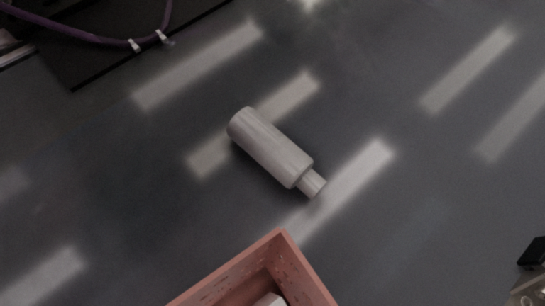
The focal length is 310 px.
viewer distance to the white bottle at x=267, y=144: 23.1 centimeters.
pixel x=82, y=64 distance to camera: 27.2 centimeters.
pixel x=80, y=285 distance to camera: 21.3 centimeters.
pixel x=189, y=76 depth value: 28.2 centimeters.
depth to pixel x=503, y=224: 25.3 centimeters.
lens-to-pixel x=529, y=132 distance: 28.8 centimeters.
